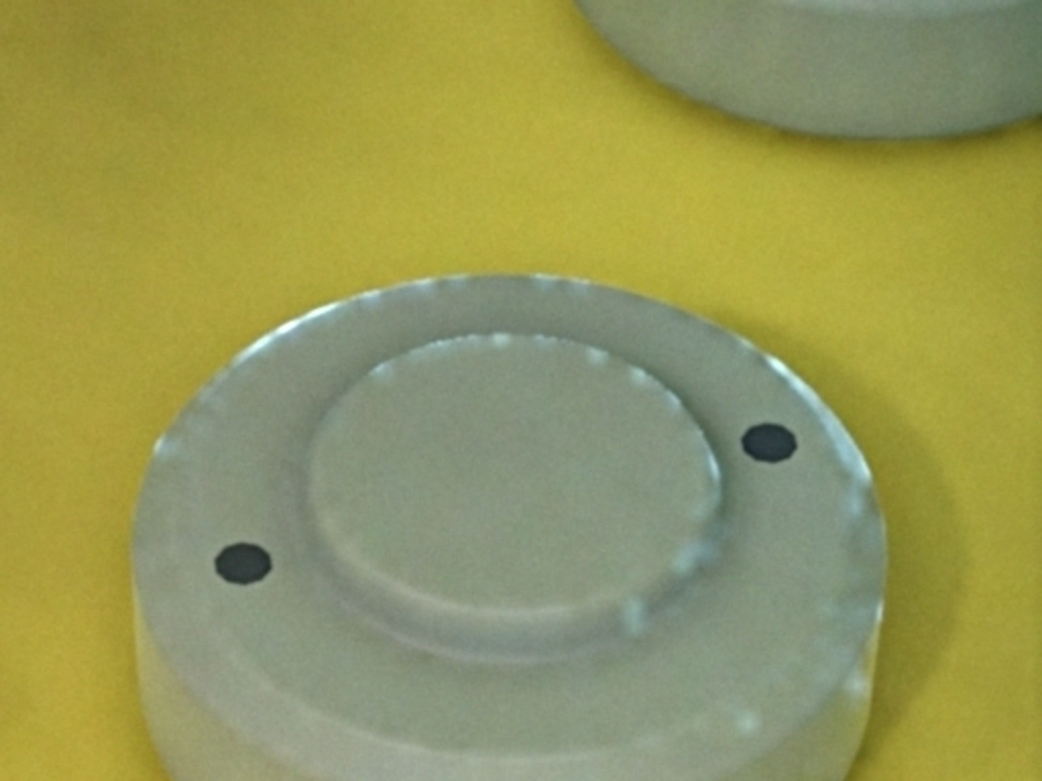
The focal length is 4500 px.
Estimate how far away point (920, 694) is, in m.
0.563
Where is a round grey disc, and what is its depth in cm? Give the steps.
Position in the image: (389, 700)
Opposite edges: (134, 609), (881, 609)
Apparent span = 881 - 134 = 747 px
True span ~ 8.9 cm
Distance = focal length * true span / apparent span = 4500 * 8.9 / 747 = 53.6 cm
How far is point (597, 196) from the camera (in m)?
0.626
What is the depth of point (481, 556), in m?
0.530
